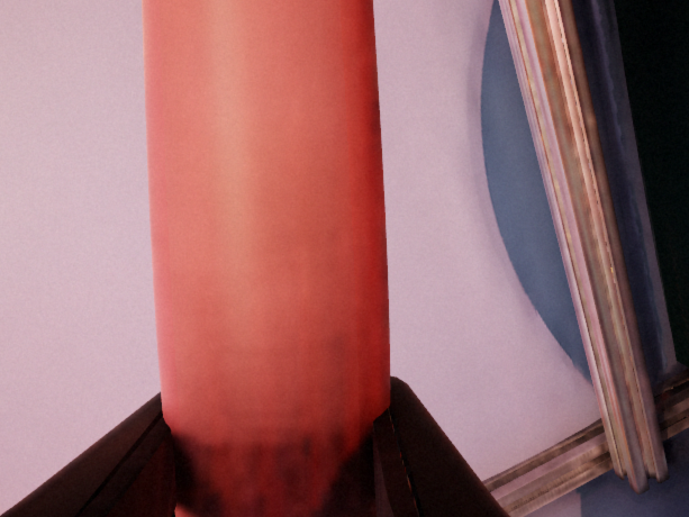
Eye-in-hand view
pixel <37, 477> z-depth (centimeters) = 46.5
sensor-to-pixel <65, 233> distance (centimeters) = 41.8
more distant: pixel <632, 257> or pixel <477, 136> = pixel <632, 257>
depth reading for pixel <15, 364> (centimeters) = 43.6
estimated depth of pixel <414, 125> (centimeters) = 44.7
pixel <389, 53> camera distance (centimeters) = 42.7
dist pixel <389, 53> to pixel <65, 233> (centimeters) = 22.6
